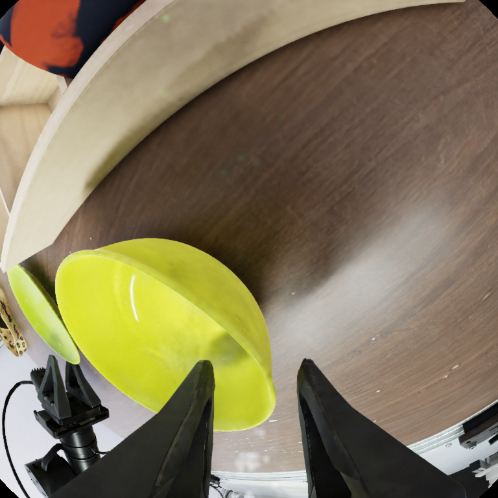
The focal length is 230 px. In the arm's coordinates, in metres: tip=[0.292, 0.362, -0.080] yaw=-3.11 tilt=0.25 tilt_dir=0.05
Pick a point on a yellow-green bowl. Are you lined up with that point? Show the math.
Yellow-green bowl: at (142, 352)
Where the gripper would land: (262, 342)
Gap right in the picture ≈ -0.077 m
Gap up in the picture ≈ -0.030 m
Picture right, in the arm's axes = (cos(yaw), sin(yaw)) = (cos(-3.11), sin(-3.11)) = (-1.000, -0.032)
Picture up, in the arm's axes = (-sin(yaw), cos(yaw)) = (0.032, -1.000)
Move = gap right × picture right + gap up × picture up = -0.077 × (-1.000, -0.032) + (-0.030) × (0.032, -1.000) = (0.076, 0.032) m
Target = tip + move = (0.292, 0.362) + (0.076, 0.032) = (0.368, 0.394) m
Distance to move = √(0.076² + 0.032²) = 0.082 m
Lined up (within 0.02 m)? 0.082 ≥ 0.02, so no
